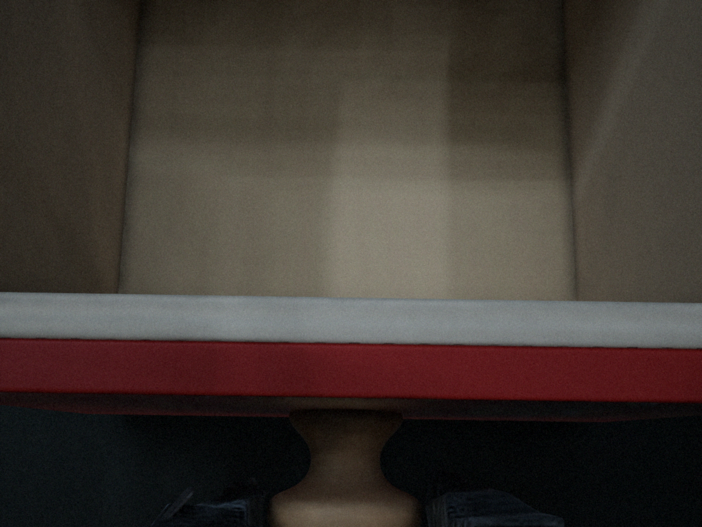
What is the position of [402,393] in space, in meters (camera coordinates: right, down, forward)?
(0.006, 0.015, 0.094)

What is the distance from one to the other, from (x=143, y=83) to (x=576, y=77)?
100 millimetres

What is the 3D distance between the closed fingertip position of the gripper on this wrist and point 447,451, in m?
0.056

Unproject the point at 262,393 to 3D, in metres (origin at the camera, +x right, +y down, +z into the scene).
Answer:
(-0.010, 0.015, 0.094)

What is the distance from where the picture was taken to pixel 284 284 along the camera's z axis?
18.1 cm

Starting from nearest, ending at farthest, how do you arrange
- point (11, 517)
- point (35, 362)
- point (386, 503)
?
point (35, 362), point (386, 503), point (11, 517)

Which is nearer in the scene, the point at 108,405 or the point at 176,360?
the point at 176,360

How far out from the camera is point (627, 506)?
7.31 inches

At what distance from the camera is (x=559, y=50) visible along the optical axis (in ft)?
0.639

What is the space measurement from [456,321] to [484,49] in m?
0.116

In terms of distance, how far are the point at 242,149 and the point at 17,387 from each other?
0.340 ft

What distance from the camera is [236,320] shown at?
9.6cm

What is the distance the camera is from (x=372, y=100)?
0.628 ft

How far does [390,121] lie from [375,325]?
0.103m

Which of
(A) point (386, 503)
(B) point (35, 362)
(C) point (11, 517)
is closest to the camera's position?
(B) point (35, 362)

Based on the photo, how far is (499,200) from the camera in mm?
186

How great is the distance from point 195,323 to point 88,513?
109 millimetres

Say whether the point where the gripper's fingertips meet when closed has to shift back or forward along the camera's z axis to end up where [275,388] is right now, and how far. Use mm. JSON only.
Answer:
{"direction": "back", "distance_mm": 44}

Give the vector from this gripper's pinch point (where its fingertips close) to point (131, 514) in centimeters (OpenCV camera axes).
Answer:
(-4.8, 1.7, 4.7)

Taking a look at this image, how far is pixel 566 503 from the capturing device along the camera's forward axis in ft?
0.609

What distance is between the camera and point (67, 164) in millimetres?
147

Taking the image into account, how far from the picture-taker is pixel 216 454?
0.614ft

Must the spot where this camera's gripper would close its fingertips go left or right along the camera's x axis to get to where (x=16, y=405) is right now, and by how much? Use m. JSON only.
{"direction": "left", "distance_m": 0.055}

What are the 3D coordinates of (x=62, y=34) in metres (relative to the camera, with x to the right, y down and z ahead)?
(-0.051, -0.040, 0.143)

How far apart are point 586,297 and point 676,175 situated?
0.051 metres

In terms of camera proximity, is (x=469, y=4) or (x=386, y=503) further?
(x=469, y=4)

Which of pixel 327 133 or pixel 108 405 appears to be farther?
pixel 327 133
